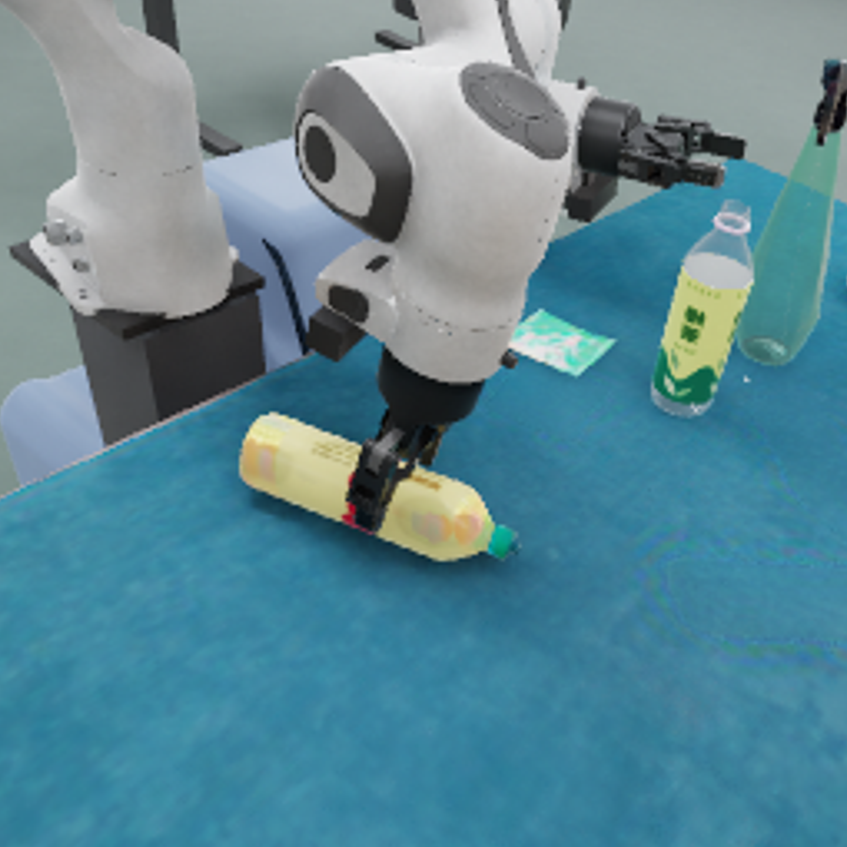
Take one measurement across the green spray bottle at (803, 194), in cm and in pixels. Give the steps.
Physical size ≈ 30.9 cm
Edge pixels: (768, 365), (832, 60)
Apparent size = √((832 - 768)² + (365 - 60)²) = 312 px
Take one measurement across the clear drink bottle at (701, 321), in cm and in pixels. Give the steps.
Physical size ≈ 21.1 cm
Edge pixels: (671, 413), (741, 202)
Apparent size = √((741 - 671)² + (413 - 202)²) = 222 px
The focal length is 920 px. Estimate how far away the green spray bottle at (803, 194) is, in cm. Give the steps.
Depth = focal length × physical size / apparent size = 920 × 30.9 / 312 = 91.1 cm
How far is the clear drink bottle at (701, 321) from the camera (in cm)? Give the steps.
Depth = focal length × physical size / apparent size = 920 × 21.1 / 222 = 87.4 cm
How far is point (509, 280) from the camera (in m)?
0.560
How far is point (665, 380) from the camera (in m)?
0.922
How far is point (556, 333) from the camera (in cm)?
101.8
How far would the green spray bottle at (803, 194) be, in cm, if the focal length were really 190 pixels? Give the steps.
Depth = focal length × physical size / apparent size = 190 × 30.9 / 312 = 18.8 cm
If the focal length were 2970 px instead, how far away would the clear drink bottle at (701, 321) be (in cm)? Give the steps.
Depth = focal length × physical size / apparent size = 2970 × 21.1 / 222 = 282.3 cm
